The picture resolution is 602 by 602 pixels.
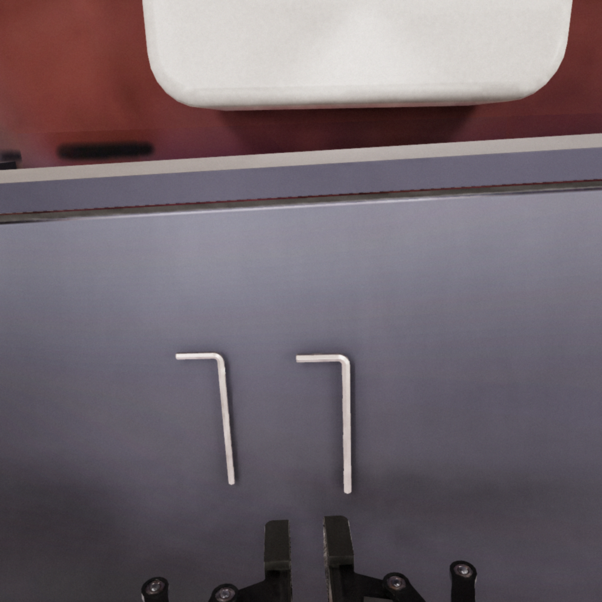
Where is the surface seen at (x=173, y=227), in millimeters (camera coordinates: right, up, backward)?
(-43, 25, -181)

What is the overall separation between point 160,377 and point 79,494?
0.210ft

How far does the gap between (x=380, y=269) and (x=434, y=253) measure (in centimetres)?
1.9

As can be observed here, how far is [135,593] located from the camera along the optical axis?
0.758ft

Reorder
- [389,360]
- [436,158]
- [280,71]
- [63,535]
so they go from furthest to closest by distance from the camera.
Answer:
[280,71] > [63,535] > [389,360] > [436,158]

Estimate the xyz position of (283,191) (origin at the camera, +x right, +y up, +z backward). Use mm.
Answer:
(-6, 36, -177)

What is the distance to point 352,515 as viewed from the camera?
0.215 meters

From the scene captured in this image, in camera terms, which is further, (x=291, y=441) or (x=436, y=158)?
(x=291, y=441)

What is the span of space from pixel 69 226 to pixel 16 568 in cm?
15.3

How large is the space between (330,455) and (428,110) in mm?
773

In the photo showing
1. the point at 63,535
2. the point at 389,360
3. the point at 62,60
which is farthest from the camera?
the point at 62,60

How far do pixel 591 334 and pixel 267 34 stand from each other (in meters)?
0.532

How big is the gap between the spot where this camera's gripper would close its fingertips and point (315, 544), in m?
0.049

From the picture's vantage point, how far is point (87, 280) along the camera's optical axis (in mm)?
187

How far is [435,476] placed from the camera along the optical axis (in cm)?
20.8

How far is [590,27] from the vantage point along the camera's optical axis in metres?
0.817

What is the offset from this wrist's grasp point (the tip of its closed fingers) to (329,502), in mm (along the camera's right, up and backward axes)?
(9, -2, -37)

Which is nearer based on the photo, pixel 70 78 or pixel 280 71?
pixel 280 71

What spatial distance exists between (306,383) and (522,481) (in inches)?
3.67

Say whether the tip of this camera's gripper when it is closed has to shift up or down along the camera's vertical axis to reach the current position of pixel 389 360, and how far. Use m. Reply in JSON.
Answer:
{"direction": "up", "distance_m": 0.057}

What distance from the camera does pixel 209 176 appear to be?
6.95 inches

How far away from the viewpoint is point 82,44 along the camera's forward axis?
33.23 inches

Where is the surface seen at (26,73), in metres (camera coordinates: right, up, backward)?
(-0.439, 0.363, -0.860)

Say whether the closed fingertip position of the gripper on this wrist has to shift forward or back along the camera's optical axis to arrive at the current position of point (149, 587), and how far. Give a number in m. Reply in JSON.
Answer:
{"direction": "back", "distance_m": 0.027}

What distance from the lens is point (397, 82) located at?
0.611m

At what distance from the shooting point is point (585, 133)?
2.838 feet
